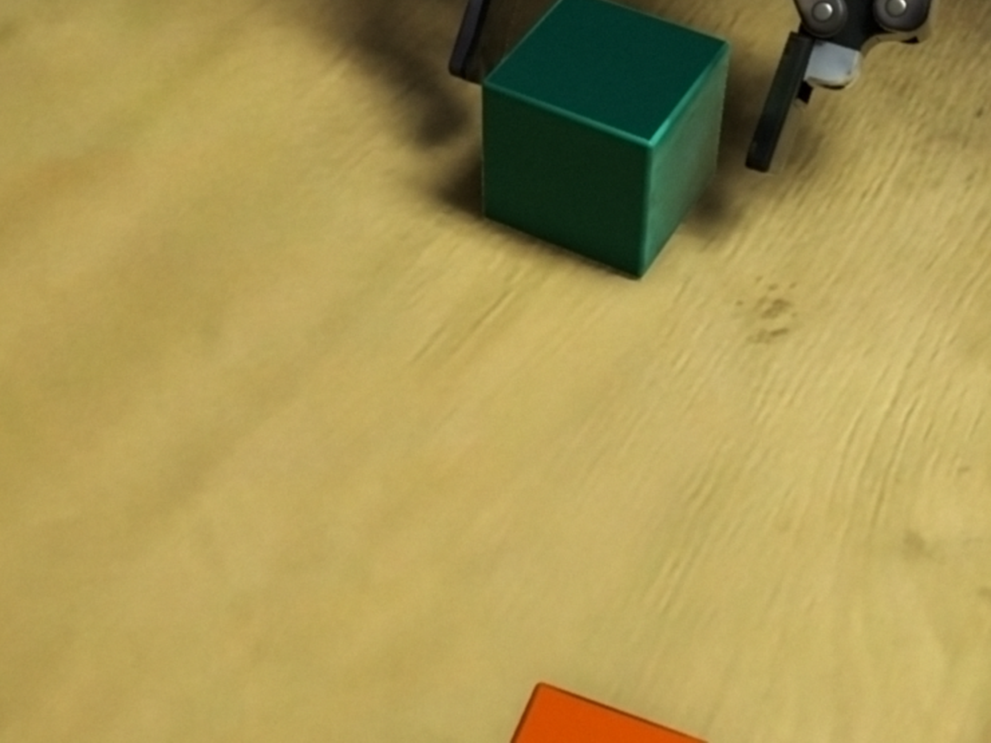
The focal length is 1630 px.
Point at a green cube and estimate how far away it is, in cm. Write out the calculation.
Pixel: (587, 129)
Opposite edges: (558, 246), (638, 10)
Span in the image = √((638 - 558)² + (246 - 10)²) = 249 px
Actual span ≈ 6.9 cm
Depth = focal length × actual span / span in the image = 1630 × 6.9 / 249 = 45.2 cm
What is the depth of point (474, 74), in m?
0.462
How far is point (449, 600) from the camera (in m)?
0.374
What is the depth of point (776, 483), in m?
0.402
